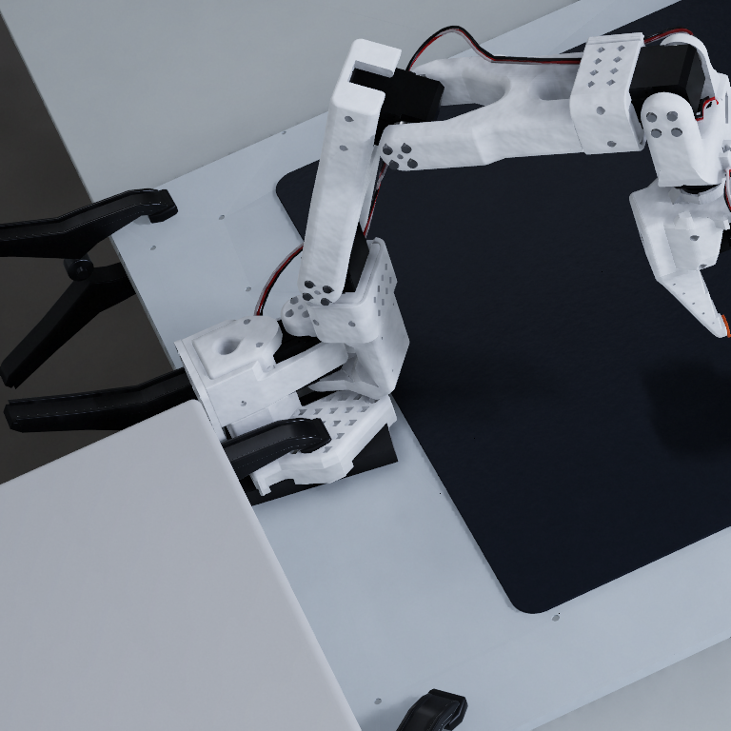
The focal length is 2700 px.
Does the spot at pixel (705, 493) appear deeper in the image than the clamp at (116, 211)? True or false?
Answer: false
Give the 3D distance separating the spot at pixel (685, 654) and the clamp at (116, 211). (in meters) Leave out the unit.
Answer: 0.50
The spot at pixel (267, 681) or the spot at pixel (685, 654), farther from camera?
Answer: spot at pixel (685, 654)
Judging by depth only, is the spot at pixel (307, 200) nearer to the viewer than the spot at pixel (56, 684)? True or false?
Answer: false
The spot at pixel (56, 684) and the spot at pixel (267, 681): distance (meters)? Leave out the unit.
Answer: 0.08
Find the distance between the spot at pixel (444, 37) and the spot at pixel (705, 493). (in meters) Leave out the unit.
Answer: 0.45
